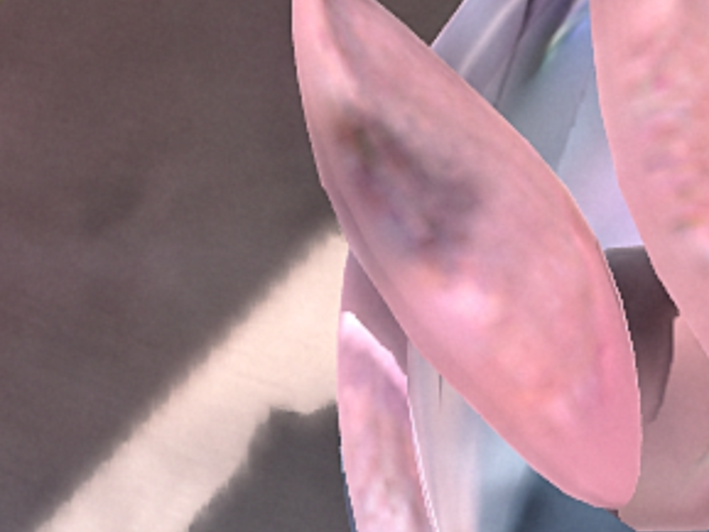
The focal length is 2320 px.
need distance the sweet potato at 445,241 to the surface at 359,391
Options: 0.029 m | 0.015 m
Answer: 0.029 m
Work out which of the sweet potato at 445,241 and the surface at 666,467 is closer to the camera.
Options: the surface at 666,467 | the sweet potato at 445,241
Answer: the sweet potato at 445,241
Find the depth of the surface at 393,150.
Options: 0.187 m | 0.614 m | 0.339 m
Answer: 0.339 m
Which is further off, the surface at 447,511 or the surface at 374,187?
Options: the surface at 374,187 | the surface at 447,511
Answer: the surface at 447,511
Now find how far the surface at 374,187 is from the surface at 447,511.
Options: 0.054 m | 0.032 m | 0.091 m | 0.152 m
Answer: 0.091 m
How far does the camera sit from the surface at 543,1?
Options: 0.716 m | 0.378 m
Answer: 0.378 m
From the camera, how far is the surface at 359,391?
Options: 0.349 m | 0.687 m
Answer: 0.349 m
